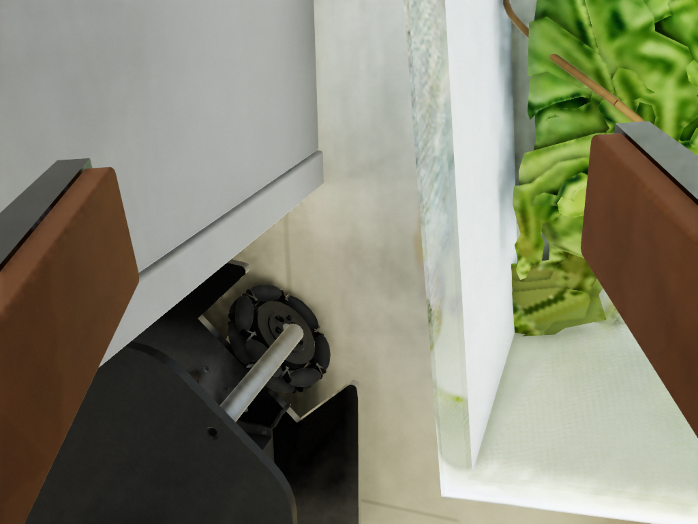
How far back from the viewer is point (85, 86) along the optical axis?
0.436m

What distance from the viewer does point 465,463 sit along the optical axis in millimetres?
581

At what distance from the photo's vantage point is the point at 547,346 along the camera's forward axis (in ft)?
2.443

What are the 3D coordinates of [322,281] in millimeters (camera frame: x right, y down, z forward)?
(-33, 24, 893)

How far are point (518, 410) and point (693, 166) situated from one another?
2.011ft

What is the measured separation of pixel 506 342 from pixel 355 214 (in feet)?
0.765

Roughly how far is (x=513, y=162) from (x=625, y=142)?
67.3 cm

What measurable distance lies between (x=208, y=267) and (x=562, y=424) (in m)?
0.329

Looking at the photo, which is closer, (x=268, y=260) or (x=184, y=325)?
(x=184, y=325)

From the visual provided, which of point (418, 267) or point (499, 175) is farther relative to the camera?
point (418, 267)

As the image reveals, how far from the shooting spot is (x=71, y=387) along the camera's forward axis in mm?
67

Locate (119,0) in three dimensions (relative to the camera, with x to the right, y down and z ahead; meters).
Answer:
(-0.144, -0.164, 0.458)

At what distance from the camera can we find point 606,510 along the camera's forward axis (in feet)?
1.818

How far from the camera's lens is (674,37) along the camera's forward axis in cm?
53.2

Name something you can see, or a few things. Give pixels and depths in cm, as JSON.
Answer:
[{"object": "thin brown rod", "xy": [600, 91], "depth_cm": 53.0}]

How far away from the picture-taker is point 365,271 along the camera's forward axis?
869 millimetres

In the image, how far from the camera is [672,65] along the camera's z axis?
534 millimetres

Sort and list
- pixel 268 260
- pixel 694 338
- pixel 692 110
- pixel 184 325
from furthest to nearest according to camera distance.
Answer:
pixel 268 260 > pixel 184 325 > pixel 692 110 > pixel 694 338
